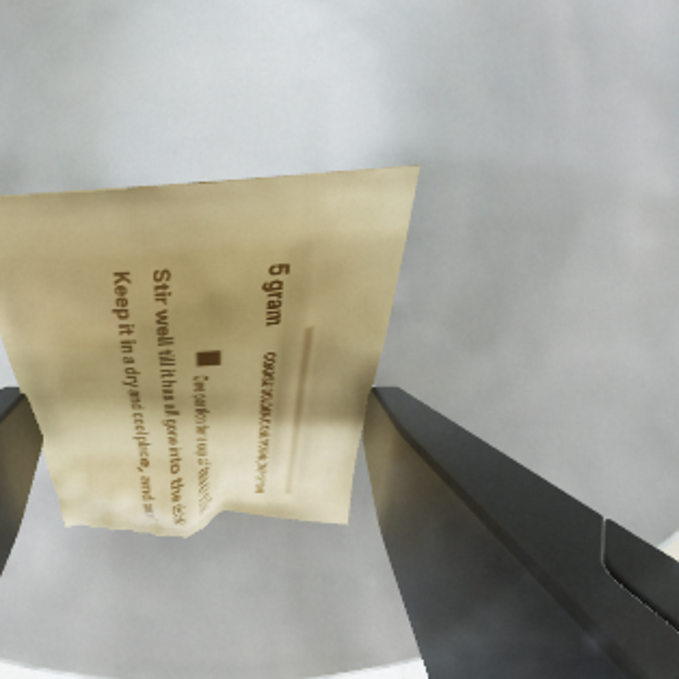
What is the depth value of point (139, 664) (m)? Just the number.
0.137
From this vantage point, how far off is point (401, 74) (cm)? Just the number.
12.2
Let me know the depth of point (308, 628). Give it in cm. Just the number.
14.7
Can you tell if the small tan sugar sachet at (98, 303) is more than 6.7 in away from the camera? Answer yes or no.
No
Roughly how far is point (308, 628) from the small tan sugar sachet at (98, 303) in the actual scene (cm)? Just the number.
10.7
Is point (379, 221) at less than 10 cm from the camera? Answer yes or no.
Yes
